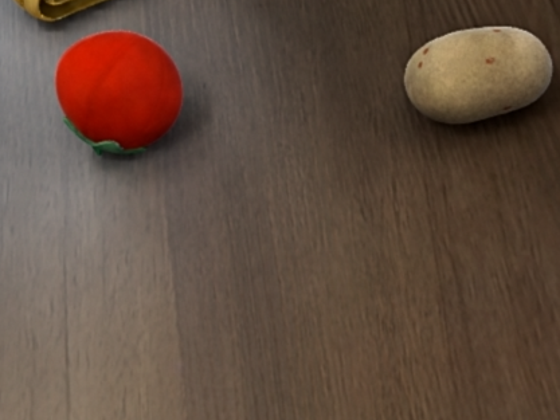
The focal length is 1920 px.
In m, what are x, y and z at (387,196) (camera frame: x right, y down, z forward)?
(0.045, -0.006, 0.803)

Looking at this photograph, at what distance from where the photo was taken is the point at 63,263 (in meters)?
0.823

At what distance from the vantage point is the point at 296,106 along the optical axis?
859 millimetres

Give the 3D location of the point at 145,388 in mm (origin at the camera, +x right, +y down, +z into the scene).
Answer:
(-52, 70, 760)

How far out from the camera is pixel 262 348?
76.0 cm

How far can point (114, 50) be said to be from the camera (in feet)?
2.754

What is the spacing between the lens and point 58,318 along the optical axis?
800mm

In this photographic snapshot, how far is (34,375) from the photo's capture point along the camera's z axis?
2.561 feet

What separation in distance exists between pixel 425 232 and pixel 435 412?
0.312ft

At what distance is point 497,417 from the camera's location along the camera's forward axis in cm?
70.5

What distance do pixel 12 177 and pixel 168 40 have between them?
0.103 meters

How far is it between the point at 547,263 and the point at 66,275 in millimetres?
205

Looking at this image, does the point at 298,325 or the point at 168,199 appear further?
the point at 168,199

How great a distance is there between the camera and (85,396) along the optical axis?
2.510 feet

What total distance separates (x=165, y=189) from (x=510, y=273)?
0.550ft

